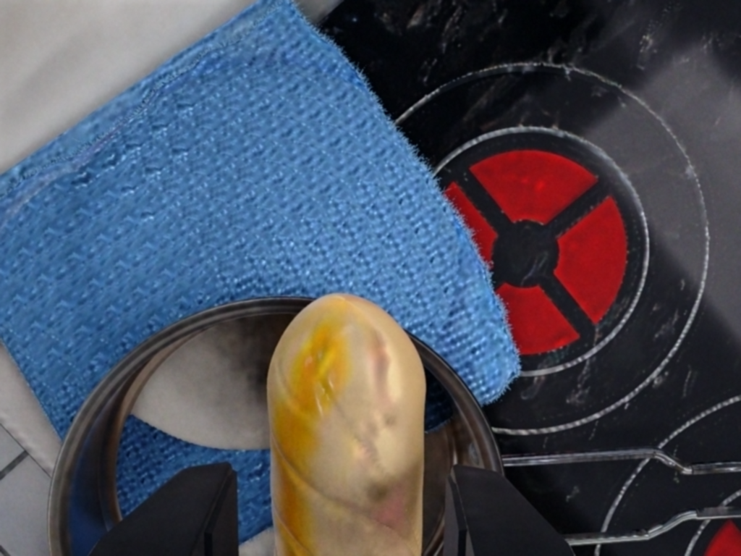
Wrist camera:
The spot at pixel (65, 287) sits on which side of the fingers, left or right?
left
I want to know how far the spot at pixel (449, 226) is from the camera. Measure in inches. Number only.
7.8
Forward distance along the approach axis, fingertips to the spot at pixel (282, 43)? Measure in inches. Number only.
1.8
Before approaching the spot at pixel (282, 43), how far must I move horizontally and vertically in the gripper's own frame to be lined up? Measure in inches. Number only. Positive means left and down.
[0.5, -3.7]
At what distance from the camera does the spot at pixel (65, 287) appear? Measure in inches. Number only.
7.8
